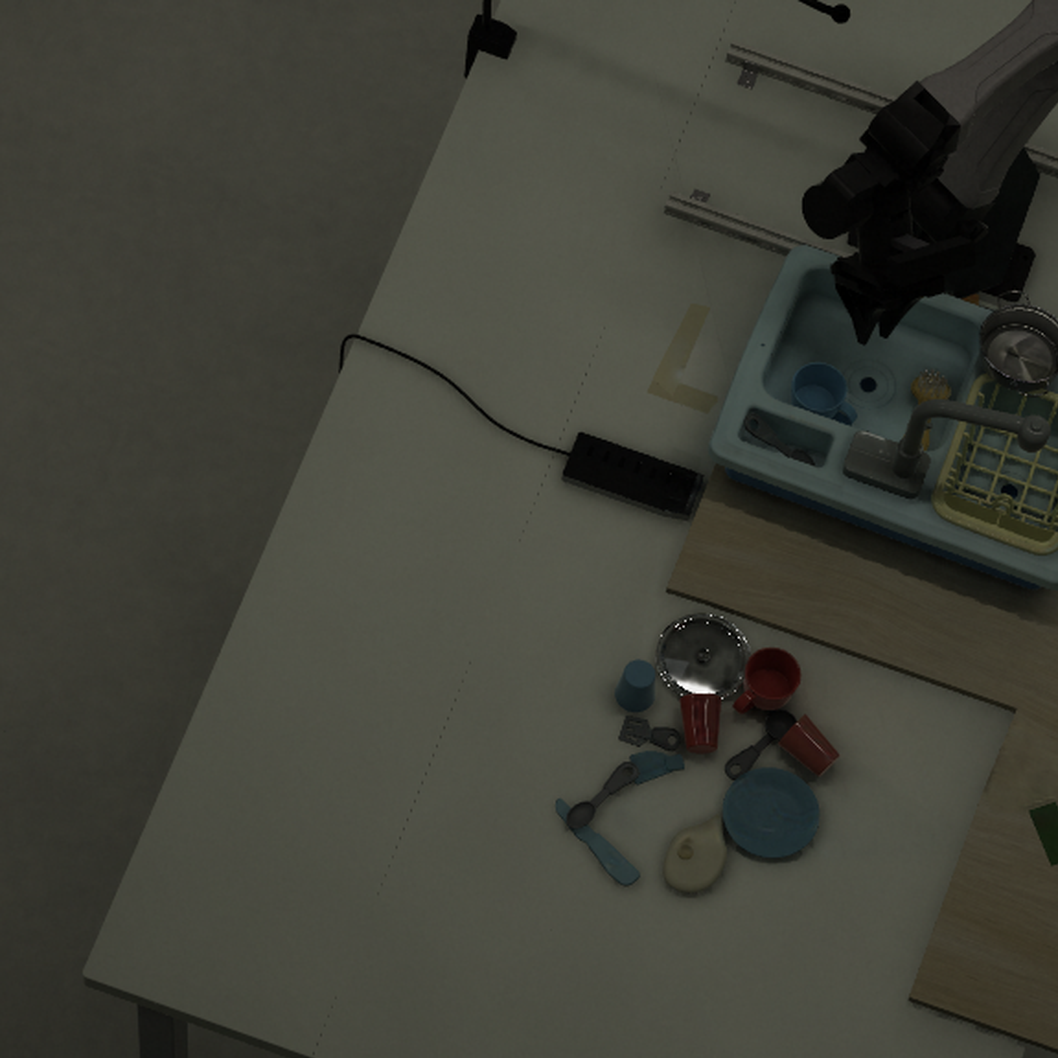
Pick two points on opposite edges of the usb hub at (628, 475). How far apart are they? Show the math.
Physical size ~ 14.1 cm
Edges: (568, 455), (695, 499)
Apparent size = sqrt((695 - 568)**2 + (499 - 455)**2) = 134 px
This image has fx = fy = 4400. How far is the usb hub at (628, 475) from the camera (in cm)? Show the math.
Depth = focal length * physical size / apparent size = 4400 * 14.1 / 134 = 463.0 cm
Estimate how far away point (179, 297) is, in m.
5.499
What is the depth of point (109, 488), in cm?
537.8
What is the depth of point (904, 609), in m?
4.598
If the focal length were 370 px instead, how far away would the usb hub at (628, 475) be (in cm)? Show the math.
Depth = focal length * physical size / apparent size = 370 * 14.1 / 134 = 38.9 cm
